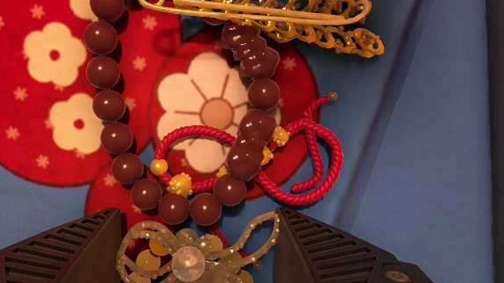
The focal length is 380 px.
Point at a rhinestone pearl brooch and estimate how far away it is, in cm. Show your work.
Pixel: (189, 256)
Endpoints: (116, 269), (258, 258)
Apparent size = sqrt((258 - 116)^2 + (269 - 258)^2) = 142 px
Physical size: about 4.9 cm
Distance = focal length * physical size / apparent size = 380 * 4.9 / 142 = 13.1 cm
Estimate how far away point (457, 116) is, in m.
0.139
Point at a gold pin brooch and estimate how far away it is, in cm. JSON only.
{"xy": [188, 2], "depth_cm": 11.7}
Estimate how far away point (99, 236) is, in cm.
11.4
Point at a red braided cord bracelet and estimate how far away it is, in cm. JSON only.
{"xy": [309, 198], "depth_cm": 13.5}
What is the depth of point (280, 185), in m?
0.143
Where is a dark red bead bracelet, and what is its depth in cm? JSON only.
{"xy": [108, 7], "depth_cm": 12.3}
